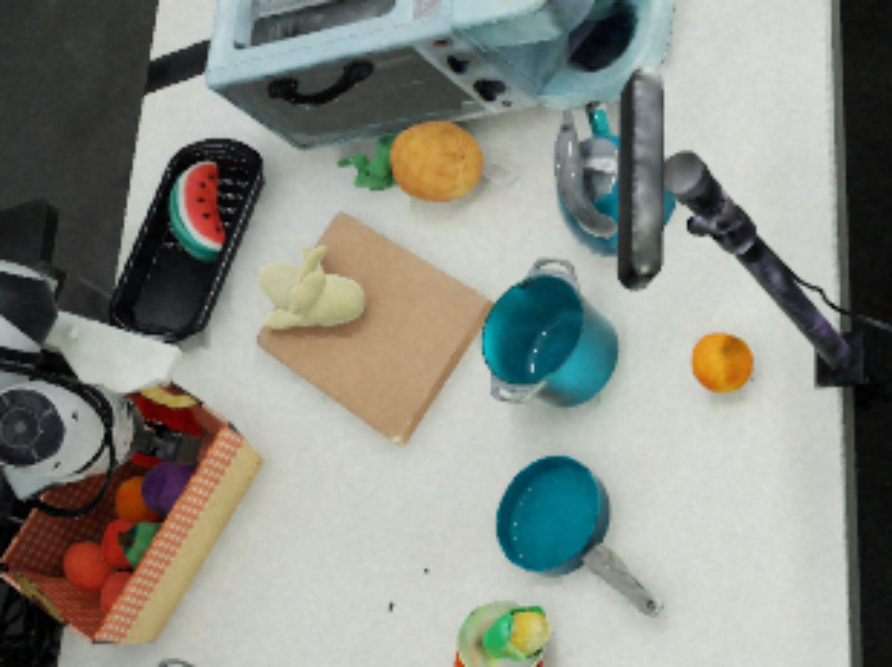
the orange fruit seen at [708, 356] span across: 0.2 feet
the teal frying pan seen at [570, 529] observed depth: 6.1 feet
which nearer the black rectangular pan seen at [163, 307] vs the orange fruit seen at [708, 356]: the orange fruit
